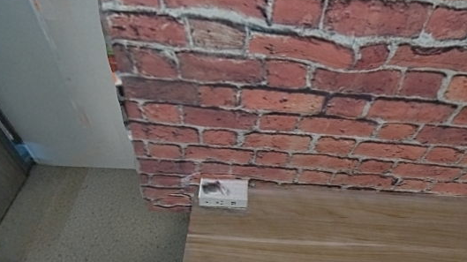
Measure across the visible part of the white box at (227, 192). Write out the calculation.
Physical size ≈ 13.9 cm
Endpoints: (198, 191), (248, 194)
Size in pixels = √((248 − 198)² + (194 − 191)²) = 50 px
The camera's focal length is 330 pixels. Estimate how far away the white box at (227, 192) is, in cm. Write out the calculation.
Depth = focal length × physical size / size in pixels = 330 × 13.9 / 50 = 91.7 cm
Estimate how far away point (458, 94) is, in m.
0.724
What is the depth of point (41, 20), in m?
1.349
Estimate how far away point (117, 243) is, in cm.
177.1
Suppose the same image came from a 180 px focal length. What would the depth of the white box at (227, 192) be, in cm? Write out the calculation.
Depth = focal length × physical size / size in pixels = 180 × 13.9 / 50 = 50.0 cm
